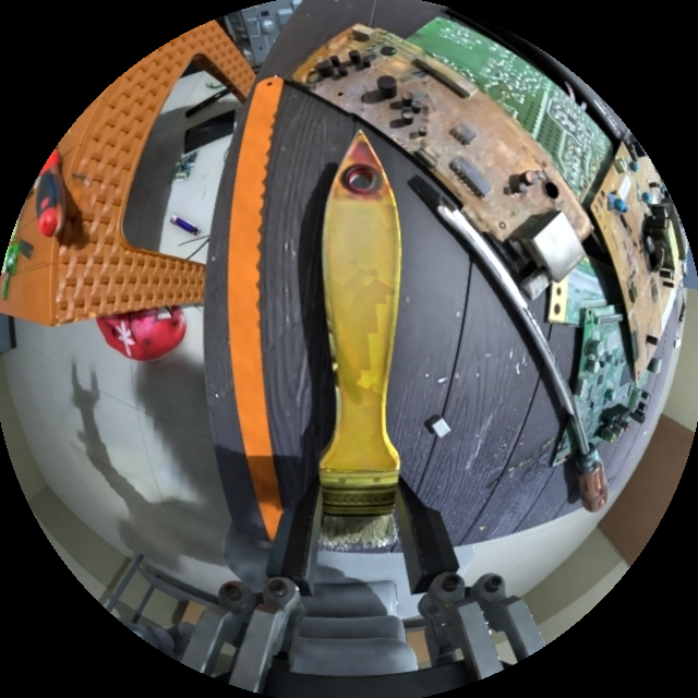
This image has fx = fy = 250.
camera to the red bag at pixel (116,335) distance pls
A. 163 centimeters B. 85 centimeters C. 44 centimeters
C. 44 centimeters
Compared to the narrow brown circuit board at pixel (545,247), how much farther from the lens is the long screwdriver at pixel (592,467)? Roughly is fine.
3 centimeters
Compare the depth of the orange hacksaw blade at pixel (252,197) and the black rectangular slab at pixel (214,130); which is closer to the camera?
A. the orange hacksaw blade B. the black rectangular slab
A. the orange hacksaw blade
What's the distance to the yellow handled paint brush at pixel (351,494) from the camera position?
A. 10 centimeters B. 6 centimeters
A. 10 centimeters
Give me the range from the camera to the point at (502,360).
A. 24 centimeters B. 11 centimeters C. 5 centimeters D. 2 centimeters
B. 11 centimeters
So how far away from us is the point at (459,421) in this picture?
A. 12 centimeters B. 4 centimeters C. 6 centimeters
A. 12 centimeters
